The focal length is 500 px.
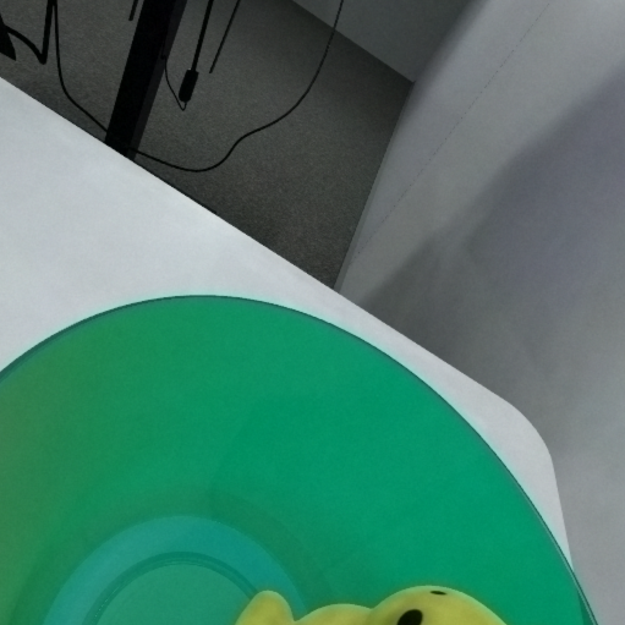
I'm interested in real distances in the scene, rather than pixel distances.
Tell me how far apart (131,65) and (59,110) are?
52.5 centimetres

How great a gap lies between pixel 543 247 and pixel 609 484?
0.291 m

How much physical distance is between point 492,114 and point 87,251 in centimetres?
102.5

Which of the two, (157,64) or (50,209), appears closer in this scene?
(50,209)

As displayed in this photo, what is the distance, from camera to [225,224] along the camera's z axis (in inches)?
12.51

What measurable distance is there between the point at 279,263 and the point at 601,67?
1.923 ft

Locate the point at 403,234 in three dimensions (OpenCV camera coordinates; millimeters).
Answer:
(201, -178, 1176)

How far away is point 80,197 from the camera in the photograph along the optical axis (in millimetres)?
262

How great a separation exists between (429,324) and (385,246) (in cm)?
62.8

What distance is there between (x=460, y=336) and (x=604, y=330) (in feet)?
0.681

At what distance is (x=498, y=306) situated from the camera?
0.533 m

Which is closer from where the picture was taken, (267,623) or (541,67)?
(267,623)

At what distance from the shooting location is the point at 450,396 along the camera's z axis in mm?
318

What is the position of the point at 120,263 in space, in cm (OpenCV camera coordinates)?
(-9.7, -2.5, 24.5)

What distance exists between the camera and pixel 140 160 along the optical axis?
149.3 centimetres

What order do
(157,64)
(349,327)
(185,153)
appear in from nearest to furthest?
(349,327) < (157,64) < (185,153)

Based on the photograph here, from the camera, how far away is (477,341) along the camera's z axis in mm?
526

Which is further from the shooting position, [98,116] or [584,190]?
[98,116]

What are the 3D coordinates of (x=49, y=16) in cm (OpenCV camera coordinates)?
(-26.3, -29.4, 48.7)

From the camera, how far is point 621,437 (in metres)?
0.298

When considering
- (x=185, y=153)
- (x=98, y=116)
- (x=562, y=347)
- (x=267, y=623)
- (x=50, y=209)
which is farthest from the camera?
(x=185, y=153)

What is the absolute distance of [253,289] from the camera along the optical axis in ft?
0.943

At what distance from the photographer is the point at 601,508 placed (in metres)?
0.281
